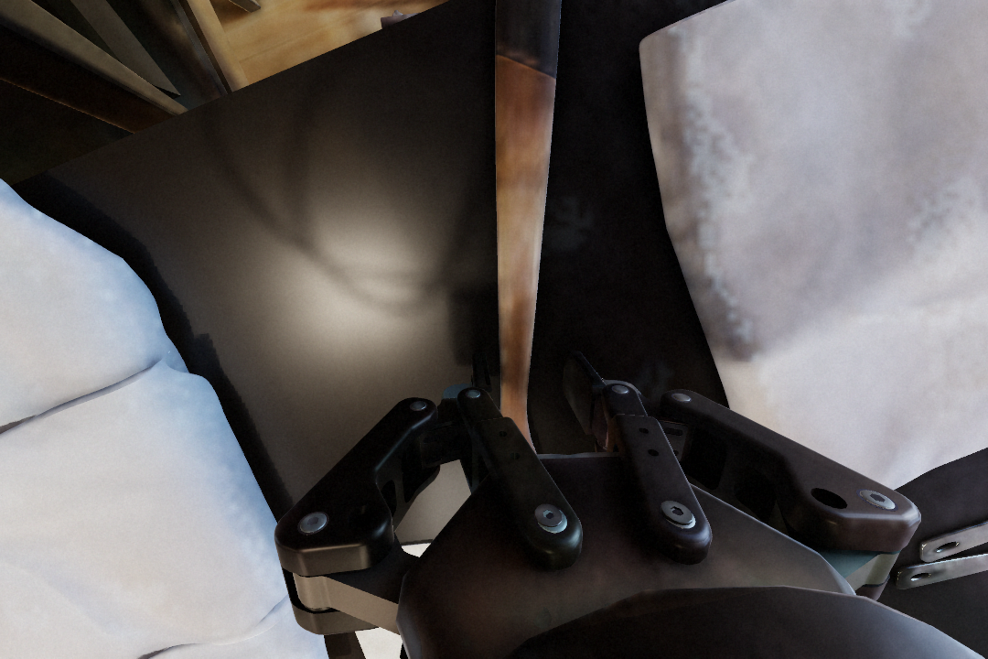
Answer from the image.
Input: Estimate the left/right move needed to align the gripper with the metal spatula @ 984,531. (Unit: m) Leave out the unit. Positive means left.
Output: -0.306
Input: Estimate the left/right move needed to align the gripper with the spot at pixel 596,230. (Unit: m) Leave out the unit. Positive means left.
Output: -0.031
Input: Estimate the left/right move needed to align the gripper with the spot at pixel 327,283. (Unit: m) Leave out the unit. Use signs: + is left.
Output: +0.091
Input: Estimate the left/right move needed to align the gripper with the spot at pixel 563,139. (Unit: m) Leave out the unit. Count left as positive.
Output: -0.013
Input: Forward distance along the gripper's axis, fingertips to the metal spatula @ 984,531? (Unit: m) Leave out the unit.
Output: 0.007
Input: How far is the spot at pixel 327,283 in front of your fingers, counting only the direction they point? (Unit: m) Leave out the unit.
Output: 0.009
